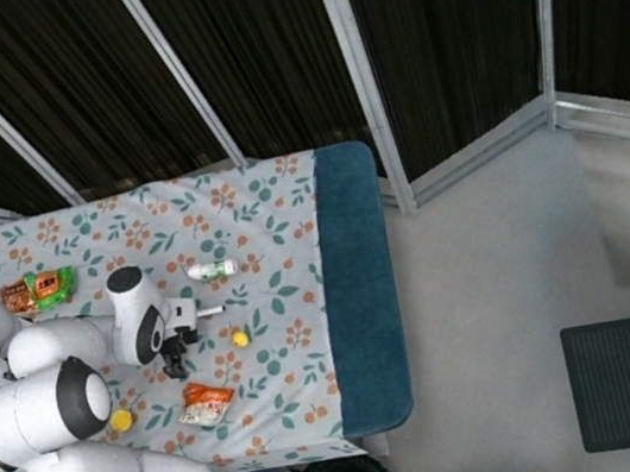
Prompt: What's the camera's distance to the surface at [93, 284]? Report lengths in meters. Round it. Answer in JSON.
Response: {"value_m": 2.1}

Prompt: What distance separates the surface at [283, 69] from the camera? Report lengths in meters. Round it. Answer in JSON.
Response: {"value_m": 2.2}

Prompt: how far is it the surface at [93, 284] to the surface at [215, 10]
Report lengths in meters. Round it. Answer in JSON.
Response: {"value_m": 0.7}

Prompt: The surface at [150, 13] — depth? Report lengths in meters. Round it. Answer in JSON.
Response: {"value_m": 2.1}

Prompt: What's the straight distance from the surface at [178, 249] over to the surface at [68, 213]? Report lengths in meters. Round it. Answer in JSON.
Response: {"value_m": 0.3}

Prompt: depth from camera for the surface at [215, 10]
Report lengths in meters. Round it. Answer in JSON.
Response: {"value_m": 2.0}

